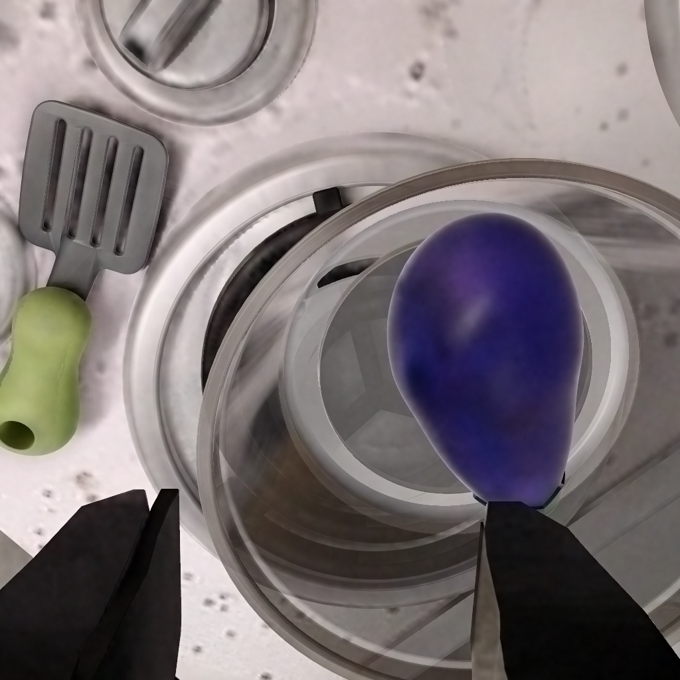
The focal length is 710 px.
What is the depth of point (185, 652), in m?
0.226
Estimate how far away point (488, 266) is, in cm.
12.6
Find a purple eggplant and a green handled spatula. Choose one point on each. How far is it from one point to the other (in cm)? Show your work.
Purple eggplant: pixel (515, 309), depth ≈ 12.6 cm
Green handled spatula: pixel (57, 344), depth ≈ 17.1 cm
Difference in the image plane ≈ 9.9 cm
Depth difference = 17.1 - 12.6 = 4.5 cm
Distance = √(difference in the image plane² + depth difference²) = √(9.9² + 4.5²) = 10.9 cm
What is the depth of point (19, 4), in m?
0.165
